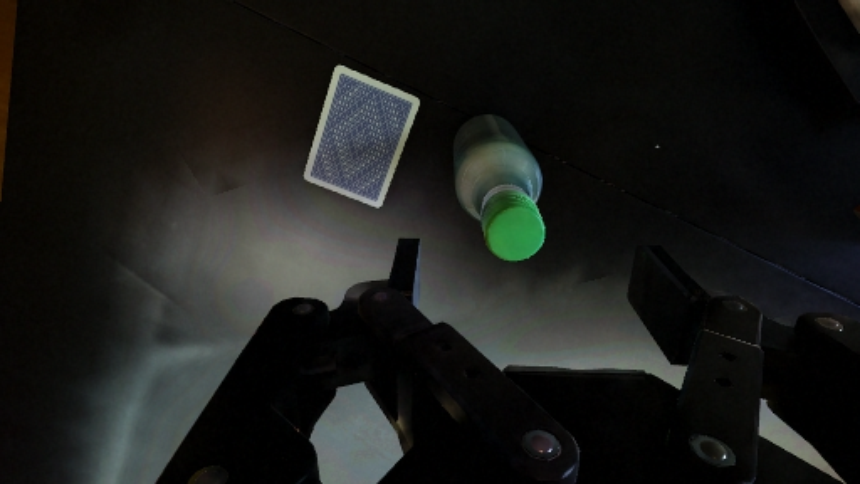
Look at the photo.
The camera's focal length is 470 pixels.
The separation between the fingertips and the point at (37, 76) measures 37.6 centimetres.
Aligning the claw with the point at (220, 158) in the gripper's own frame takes 20.0 centimetres to the left and 1.5 centimetres down.
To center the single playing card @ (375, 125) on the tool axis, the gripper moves 8.0 centimetres to the left and 1.1 centimetres up.
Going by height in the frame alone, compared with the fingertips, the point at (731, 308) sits lower.
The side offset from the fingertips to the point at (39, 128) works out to 33.4 centimetres to the left.
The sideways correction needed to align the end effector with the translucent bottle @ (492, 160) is 0.4 centimetres to the left.
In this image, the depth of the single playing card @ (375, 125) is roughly 34.0 centimetres.
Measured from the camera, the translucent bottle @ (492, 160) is 24.0 centimetres away.
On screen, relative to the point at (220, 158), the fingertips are lower.
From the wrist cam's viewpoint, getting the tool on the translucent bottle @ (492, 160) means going up.
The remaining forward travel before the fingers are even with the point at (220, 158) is 19.0 centimetres.
